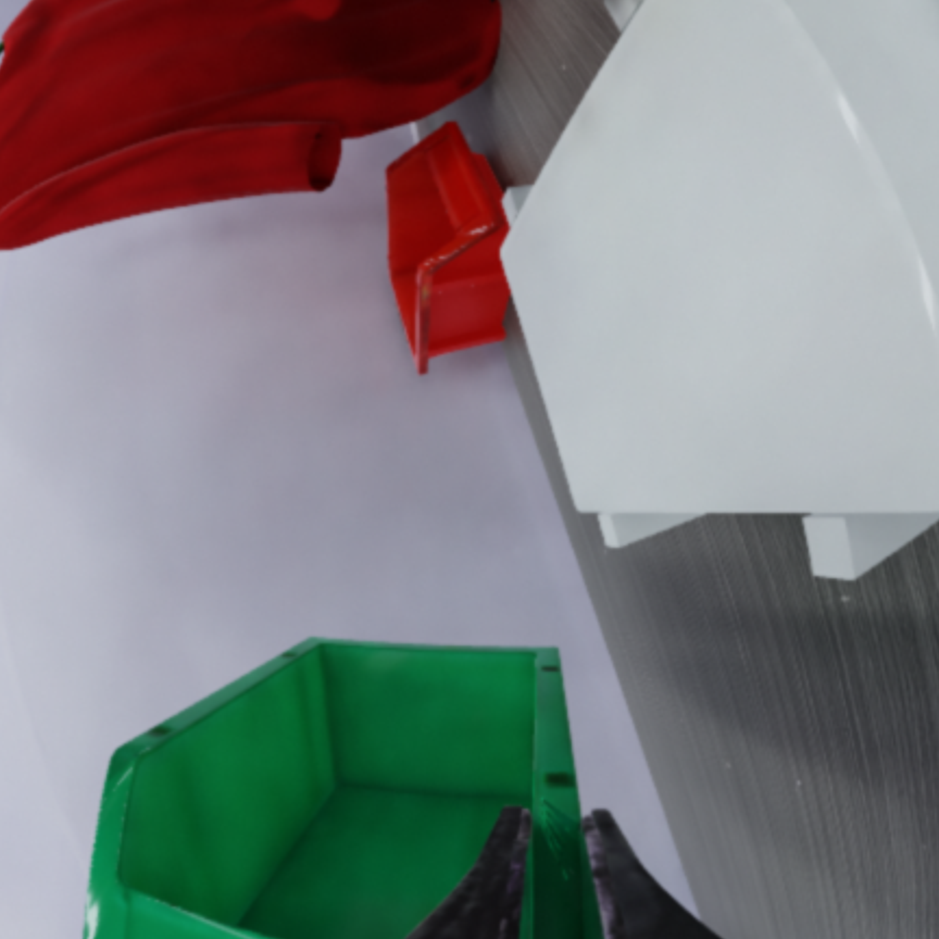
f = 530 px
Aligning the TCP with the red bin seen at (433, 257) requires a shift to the left.
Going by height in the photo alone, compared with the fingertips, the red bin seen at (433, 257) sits higher.
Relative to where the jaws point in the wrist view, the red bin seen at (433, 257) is 9.9 inches up.
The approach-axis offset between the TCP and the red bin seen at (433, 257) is 8.0 inches.
